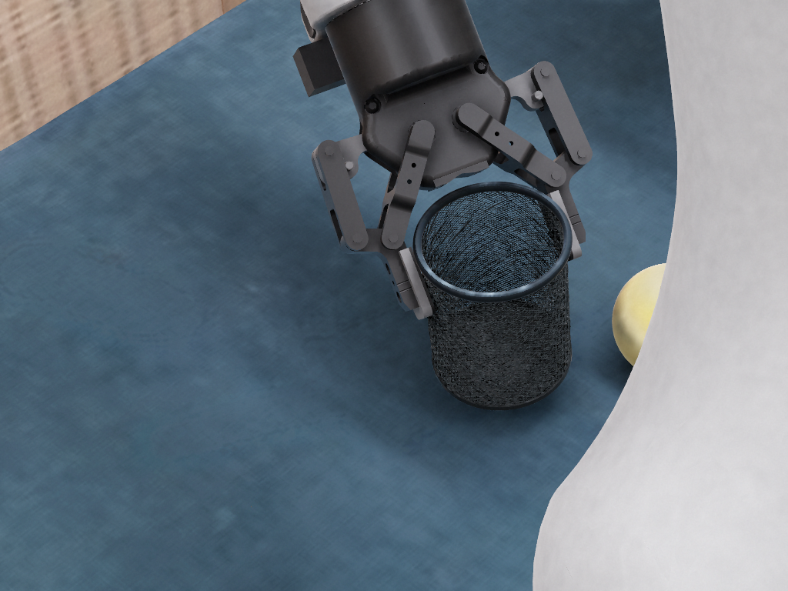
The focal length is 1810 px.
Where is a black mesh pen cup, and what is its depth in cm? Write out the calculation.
Location: (490, 363)
Edge pixels: (492, 181), (492, 410)
Size in the image = 410 - 181 = 229 px
Actual size ≈ 12.5 cm
Depth = focal length · actual size / size in the image = 1810 · 12.5 / 229 = 98.8 cm
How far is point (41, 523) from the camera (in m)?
0.977
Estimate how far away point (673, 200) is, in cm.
114.1
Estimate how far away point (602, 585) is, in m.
0.471
